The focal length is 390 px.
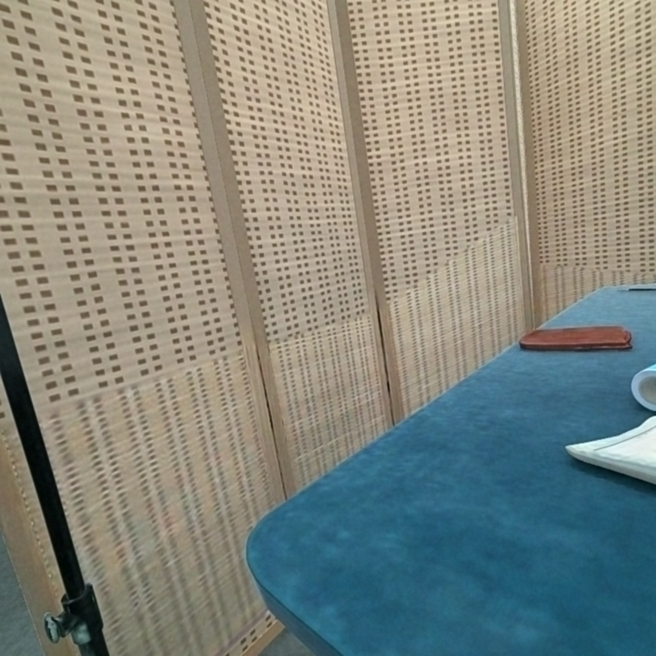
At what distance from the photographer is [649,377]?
430 mm

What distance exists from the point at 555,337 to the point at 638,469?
0.443 metres

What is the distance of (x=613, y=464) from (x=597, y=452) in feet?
0.057

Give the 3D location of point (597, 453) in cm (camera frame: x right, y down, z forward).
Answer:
(23.9, 11.1, 34.6)

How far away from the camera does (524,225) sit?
3.781ft

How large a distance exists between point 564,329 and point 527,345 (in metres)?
0.111

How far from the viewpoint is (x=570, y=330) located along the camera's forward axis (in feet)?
2.441

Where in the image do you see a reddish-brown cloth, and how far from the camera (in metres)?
(592, 341), 0.665 metres

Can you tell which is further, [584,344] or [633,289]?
[633,289]

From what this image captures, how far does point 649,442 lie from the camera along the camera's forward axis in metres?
0.335

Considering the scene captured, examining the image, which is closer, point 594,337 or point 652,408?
point 652,408

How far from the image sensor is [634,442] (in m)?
0.343

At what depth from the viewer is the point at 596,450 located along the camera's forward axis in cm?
34.9

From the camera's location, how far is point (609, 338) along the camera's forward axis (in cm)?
66.1

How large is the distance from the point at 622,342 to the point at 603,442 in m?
0.374

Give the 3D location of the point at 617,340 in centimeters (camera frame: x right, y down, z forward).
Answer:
(48.3, 2.1, 64.8)

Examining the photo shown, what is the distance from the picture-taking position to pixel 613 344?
64.6 cm

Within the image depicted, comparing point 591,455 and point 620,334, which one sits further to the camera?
point 620,334

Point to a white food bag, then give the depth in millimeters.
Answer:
(631, 457), 328 millimeters
